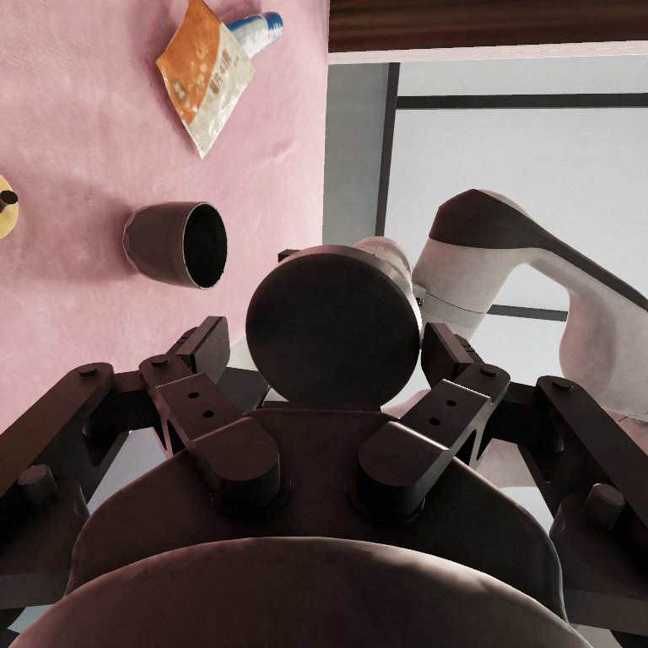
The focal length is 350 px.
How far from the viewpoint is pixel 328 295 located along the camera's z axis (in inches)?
5.71

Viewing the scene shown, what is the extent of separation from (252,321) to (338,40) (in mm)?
1198

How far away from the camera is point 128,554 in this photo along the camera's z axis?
0.054m

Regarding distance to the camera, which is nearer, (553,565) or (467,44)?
(553,565)

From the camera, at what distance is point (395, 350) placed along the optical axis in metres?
0.148

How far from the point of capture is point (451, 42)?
968 mm

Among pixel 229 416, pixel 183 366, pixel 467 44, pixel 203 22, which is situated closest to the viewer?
pixel 229 416

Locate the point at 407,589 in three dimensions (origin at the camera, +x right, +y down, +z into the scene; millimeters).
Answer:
(7, 21, 27)

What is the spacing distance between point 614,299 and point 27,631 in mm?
472

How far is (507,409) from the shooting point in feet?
0.332

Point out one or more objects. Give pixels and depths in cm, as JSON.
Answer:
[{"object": "black container", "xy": [191, 237], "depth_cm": 34.0}]

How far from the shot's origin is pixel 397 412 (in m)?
0.660

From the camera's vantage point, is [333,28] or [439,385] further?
[333,28]

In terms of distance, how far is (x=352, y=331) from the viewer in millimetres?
149

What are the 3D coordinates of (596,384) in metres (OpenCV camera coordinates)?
(0.314, 0.070, 0.399)

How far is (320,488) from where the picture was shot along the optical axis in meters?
0.066

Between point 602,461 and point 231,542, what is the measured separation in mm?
79

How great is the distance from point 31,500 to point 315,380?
10.9 cm
